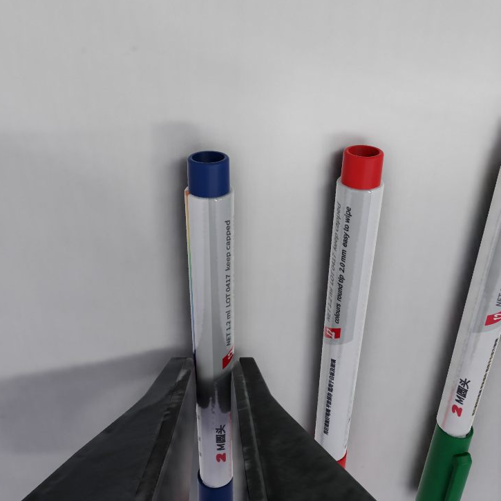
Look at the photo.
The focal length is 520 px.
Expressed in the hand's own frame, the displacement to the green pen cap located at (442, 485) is 7.3 cm to the right, 3.8 cm down and 2.0 cm forward.
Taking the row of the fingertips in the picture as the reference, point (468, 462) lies below it.
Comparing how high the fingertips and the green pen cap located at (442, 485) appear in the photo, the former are higher.
